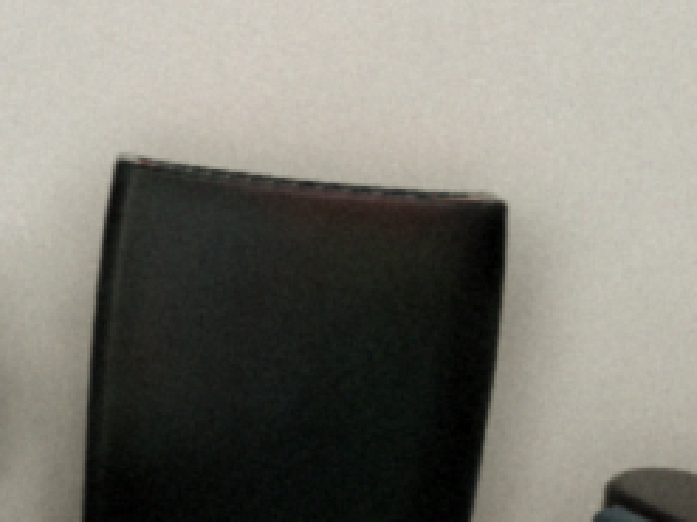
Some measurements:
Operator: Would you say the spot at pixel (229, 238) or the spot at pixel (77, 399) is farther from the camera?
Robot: I'd go with the spot at pixel (77, 399).
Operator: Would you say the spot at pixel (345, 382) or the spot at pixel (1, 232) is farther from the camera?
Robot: I'd go with the spot at pixel (1, 232).
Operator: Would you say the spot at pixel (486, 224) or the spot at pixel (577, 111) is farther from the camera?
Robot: I'd go with the spot at pixel (577, 111).
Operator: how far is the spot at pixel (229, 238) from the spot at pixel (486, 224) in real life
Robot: 0.031 m
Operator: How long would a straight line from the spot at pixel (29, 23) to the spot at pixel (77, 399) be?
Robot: I get 0.052 m.
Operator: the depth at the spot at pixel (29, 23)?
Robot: 0.223 m, roughly.
